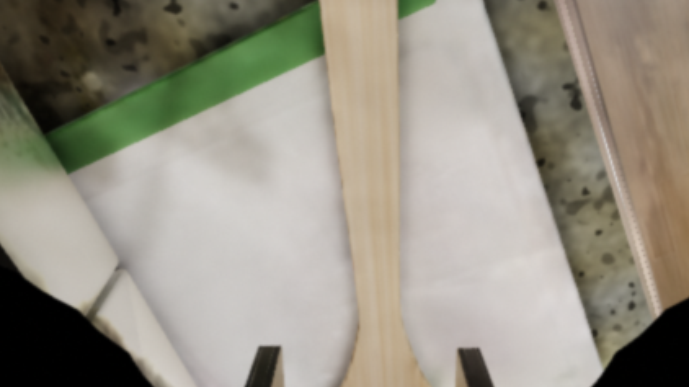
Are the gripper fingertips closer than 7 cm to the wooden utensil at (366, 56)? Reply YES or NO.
NO
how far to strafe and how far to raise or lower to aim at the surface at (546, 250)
7.8 cm right, 1.0 cm up
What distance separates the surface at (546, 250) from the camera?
27.2 cm
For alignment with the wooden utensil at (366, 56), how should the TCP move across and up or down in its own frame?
0.1 cm left, 9.2 cm up
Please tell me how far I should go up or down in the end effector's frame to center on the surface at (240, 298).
1.7 cm down
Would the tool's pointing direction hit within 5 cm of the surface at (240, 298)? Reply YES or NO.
NO
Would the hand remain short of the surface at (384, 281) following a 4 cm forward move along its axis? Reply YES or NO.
YES
